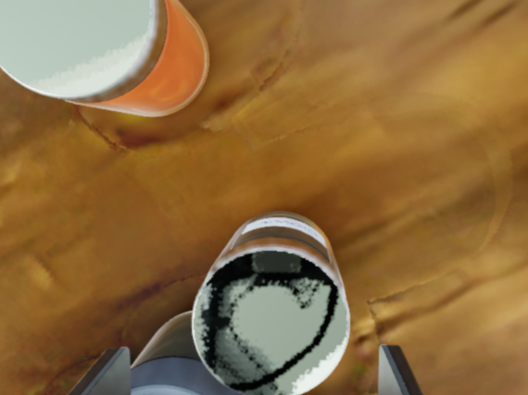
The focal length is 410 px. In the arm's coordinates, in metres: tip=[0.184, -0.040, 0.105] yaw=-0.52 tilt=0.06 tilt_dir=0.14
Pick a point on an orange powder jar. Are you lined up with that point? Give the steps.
Orange powder jar: pixel (182, 43)
Where the gripper would land: (260, 326)
Gap right in the picture ≈ -0.039 m
Gap up in the picture ≈ 0.131 m
Picture right, in the arm's axes = (cos(yaw), sin(yaw)) = (cos(-0.52), sin(-0.52)) = (0.868, -0.497)
Picture up, in the arm's axes = (-sin(yaw), cos(yaw)) = (0.497, 0.868)
Move = gap right · picture right + gap up · picture up = -0.039 · (0.868, -0.497) + 0.131 · (0.497, 0.868) = (0.031, 0.133) m
New position = tip + move = (0.184, -0.040) + (0.031, 0.133) = (0.215, 0.093) m
Distance to move = √(0.031² + 0.133²) = 0.137 m
Lined up (within 0.02 m)? 0.137 ≥ 0.02, so no
